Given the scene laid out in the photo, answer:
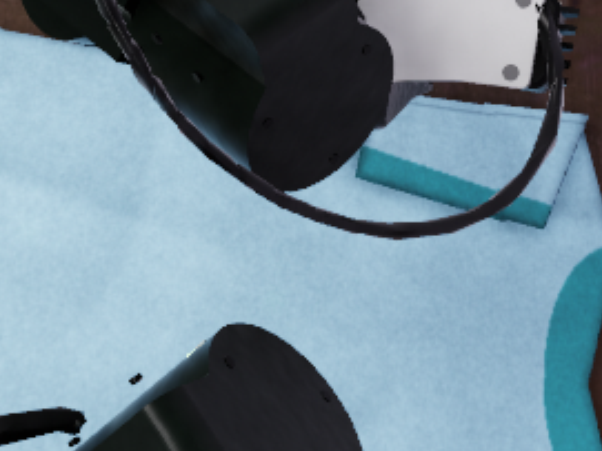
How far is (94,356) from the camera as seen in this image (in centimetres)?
66.1

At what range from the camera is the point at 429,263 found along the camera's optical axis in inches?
27.64

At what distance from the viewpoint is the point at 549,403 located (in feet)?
2.252

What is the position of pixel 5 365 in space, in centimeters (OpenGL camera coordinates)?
(-13.7, -6.4, -65.4)

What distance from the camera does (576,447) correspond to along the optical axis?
68.0 cm

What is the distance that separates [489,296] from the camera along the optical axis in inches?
27.59

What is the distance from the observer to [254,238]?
2.272ft

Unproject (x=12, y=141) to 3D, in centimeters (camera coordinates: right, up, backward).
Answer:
(-14.3, 4.3, -69.1)

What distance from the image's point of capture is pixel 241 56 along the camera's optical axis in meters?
0.374

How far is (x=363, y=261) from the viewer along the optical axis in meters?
0.697

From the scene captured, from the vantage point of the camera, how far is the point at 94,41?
0.420 m
